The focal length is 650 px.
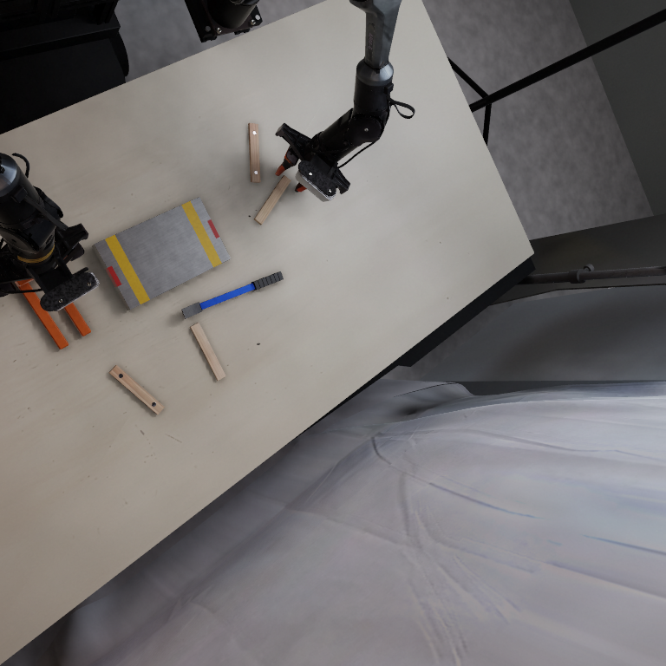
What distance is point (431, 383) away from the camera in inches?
72.22

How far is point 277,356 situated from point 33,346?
16.64 inches

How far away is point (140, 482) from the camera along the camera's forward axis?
1.110 metres

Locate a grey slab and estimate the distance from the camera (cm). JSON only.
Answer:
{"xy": [166, 253], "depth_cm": 111.5}

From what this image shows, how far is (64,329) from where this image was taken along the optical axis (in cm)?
105.7

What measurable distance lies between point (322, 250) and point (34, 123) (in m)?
0.545

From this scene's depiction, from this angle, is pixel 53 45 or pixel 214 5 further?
pixel 53 45

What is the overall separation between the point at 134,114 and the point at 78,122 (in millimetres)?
95

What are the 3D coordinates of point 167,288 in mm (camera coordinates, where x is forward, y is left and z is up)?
(1115, 282, 76)

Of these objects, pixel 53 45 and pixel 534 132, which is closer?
pixel 53 45

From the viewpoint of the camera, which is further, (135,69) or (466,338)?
(466,338)

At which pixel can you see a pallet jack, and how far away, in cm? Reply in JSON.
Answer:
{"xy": [55, 331], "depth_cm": 103.8}

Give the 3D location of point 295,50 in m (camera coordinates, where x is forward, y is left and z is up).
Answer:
(1.270, 0.073, 0.548)

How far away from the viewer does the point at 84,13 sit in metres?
1.566

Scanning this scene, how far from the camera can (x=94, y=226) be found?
1083mm

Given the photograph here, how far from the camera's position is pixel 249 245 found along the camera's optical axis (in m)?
1.215

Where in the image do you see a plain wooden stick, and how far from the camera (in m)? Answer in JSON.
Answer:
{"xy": [262, 214], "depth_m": 1.221}

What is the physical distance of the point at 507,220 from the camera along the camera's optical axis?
5.017 feet

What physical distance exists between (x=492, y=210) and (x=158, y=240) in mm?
783

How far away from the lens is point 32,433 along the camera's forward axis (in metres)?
1.031
